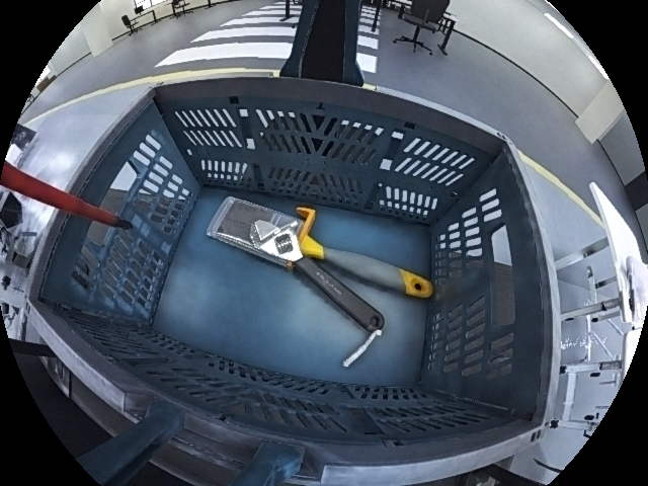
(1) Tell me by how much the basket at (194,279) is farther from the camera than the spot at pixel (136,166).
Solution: 2.9 in
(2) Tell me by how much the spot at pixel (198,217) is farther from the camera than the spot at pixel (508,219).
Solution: 4.6 in
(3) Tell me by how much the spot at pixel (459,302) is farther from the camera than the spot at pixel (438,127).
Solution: 1.2 in
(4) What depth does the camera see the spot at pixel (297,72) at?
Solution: 4.5 in
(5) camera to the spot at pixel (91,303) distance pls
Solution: 4.0 in
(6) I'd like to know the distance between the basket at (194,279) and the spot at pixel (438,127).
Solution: 10.0 in
